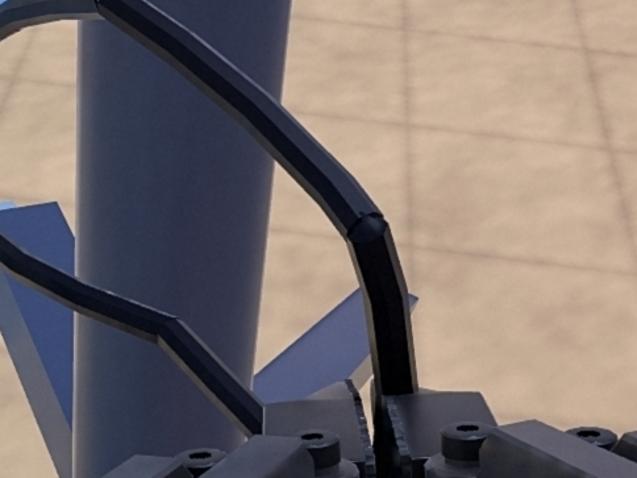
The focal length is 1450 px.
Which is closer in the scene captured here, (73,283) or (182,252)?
(73,283)

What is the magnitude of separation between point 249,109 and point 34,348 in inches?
31.03

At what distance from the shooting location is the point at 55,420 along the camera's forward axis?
0.938m

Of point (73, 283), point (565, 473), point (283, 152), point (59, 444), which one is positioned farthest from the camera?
point (59, 444)

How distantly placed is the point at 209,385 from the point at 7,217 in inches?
32.90

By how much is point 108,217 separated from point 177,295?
52mm

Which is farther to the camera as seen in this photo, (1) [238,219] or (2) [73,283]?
(1) [238,219]

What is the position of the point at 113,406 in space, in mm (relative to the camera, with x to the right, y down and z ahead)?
(-108, 88, 762)

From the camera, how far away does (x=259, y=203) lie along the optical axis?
2.326ft

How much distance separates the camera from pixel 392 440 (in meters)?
0.185

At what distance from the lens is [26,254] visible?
0.280m

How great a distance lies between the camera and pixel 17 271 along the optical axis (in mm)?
278

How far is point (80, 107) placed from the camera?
68.2 cm

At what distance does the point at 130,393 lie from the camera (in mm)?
750

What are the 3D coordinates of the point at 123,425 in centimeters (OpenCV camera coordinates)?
(-10.3, 9.9, 76.6)

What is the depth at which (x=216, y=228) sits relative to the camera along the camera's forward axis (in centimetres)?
69.2

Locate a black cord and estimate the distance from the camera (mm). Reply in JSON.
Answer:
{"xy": [381, 315], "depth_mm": 192}

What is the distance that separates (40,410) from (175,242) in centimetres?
32.8
